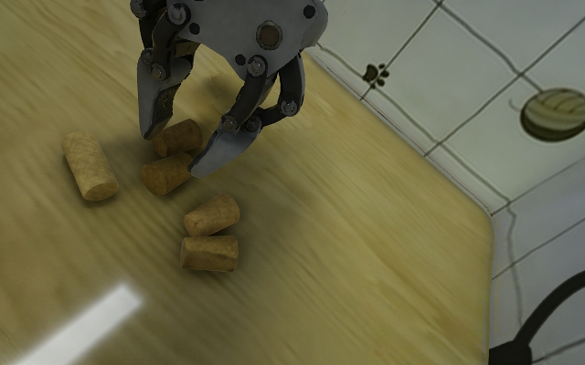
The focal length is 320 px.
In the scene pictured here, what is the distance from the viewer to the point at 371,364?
0.22 m

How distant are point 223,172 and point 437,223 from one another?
24.9cm

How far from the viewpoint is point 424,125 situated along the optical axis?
43.2 centimetres

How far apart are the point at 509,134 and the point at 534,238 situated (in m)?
0.13

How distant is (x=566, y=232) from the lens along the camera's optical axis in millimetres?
296

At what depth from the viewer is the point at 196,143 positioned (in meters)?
0.24

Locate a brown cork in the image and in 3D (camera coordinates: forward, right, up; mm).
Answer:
[164,170], at (203, -80, 8)

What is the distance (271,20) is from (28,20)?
0.737ft

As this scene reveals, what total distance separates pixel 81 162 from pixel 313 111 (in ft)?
0.82

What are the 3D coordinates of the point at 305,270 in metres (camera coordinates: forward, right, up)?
(0.237, 0.010, -0.065)

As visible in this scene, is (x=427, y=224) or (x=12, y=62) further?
(x=427, y=224)

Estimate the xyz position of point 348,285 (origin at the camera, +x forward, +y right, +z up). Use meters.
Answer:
(0.249, 0.043, -0.079)

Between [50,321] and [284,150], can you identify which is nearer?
[50,321]

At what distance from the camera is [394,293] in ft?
0.88

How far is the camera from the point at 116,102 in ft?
0.80

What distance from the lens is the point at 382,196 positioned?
343mm

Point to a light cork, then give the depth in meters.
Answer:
[91,172], 0.182 meters

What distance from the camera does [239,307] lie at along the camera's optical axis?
7.75 inches
